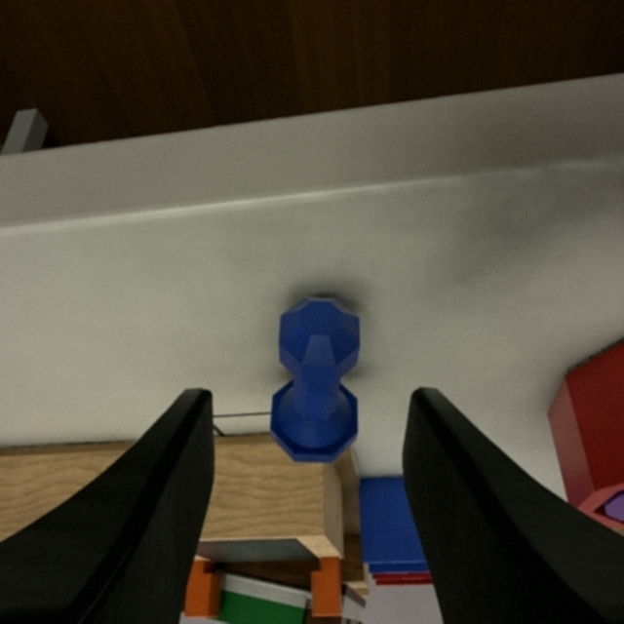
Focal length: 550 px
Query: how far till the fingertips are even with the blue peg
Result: Looking down the gripper's axis, the fingertips are behind the blue peg by 13 millimeters.
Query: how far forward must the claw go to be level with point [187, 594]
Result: The along-axis distance from the fingertips to point [187, 594] works out to 88 millimeters.
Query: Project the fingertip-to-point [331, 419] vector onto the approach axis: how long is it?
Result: The forward offset of point [331, 419] from the gripper's fingertips along the tool axis is 36 millimeters.
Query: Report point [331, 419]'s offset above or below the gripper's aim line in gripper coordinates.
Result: The up/down move of the end effector in its own frame that lines it up with point [331, 419] is 25 millimeters down.
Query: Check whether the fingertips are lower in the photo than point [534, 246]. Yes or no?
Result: Yes.
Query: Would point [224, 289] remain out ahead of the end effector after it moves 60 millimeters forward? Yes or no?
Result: no
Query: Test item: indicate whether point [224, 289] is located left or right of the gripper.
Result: Relative to my fingers, point [224, 289] is on my left.
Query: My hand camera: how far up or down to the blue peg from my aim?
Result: The TCP, moving up or down in the tool frame to center on the blue peg, needs to go 15 millimeters up.
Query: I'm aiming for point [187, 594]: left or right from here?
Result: To line up with point [187, 594], the gripper must shift left.
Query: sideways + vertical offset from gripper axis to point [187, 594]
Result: The alignment correction needed for point [187, 594] in the end effector's frame is 60 millimeters left and 167 millimeters down.
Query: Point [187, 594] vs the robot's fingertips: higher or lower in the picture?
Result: Point [187, 594] is lower in the picture.
